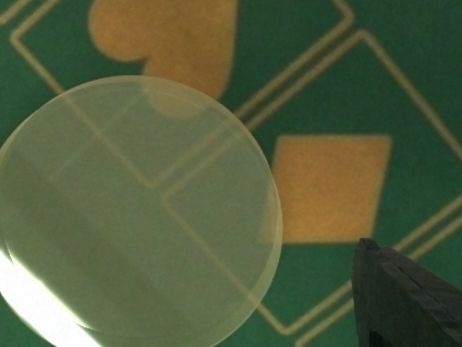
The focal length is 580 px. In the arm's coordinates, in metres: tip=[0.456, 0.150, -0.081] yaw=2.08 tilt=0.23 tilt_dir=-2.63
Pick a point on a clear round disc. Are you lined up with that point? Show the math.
Clear round disc: pixel (150, 228)
Going straight down, the gripper lands at: (138, 235)
Gap right in the image ≈ 0.002 m
Gap up in the image ≈ 0.001 m
Image right, in the arm's axes = (cos(yaw), sin(yaw)) = (cos(2.08), sin(2.08)) = (-0.487, 0.873)
Image up, in the arm's axes = (-sin(yaw), cos(yaw)) = (-0.873, -0.487)
Move = gap right × image right + gap up × image up = 0.002 × (-0.487, 0.873) + 0.001 × (-0.873, -0.487) = (-0.002, 0.001) m
New position = tip + move = (0.456, 0.150) + (-0.002, 0.001) = (0.454, 0.151) m
Length of the move = √((-0.002)² + 0.001²) = 0.002 m
Lined up (within 0.02 m)? 0.002 < 0.02, so yes
